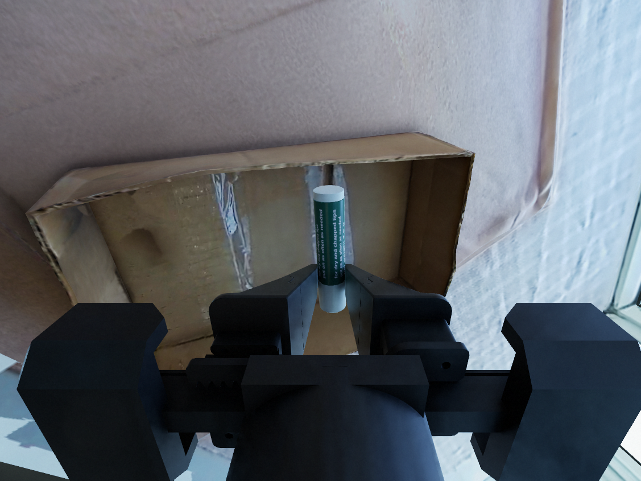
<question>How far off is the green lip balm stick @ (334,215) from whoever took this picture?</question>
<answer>The distance from the camera to the green lip balm stick @ (334,215) is 0.160 m.</answer>
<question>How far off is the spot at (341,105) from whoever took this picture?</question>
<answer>The distance from the camera to the spot at (341,105) is 0.242 m.</answer>
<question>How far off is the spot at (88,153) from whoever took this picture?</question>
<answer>The distance from the camera to the spot at (88,153) is 0.201 m.</answer>
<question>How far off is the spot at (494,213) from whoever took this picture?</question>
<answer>The distance from the camera to the spot at (494,213) is 0.371 m.</answer>
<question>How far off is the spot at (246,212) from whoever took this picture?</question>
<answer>The distance from the camera to the spot at (246,212) is 0.255 m.</answer>
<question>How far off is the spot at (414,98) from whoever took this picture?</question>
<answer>The distance from the camera to the spot at (414,98) is 0.261 m.</answer>
